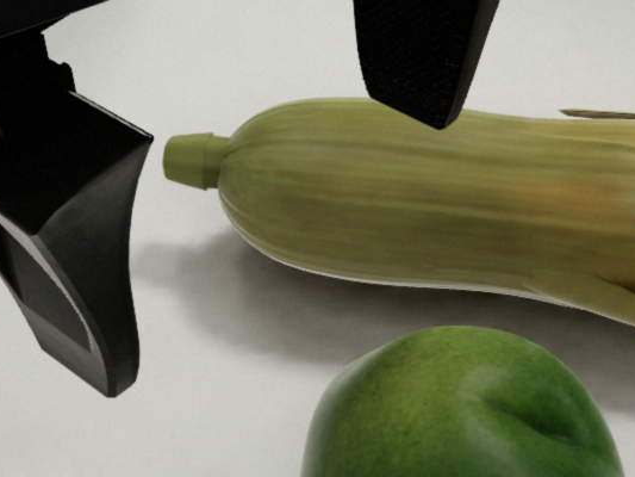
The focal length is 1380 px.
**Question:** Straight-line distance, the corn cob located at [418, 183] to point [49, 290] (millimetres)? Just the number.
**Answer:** 136

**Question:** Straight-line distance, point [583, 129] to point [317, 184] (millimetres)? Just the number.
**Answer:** 69

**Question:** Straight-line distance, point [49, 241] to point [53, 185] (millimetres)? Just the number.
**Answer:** 12

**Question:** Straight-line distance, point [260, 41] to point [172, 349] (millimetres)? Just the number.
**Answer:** 135

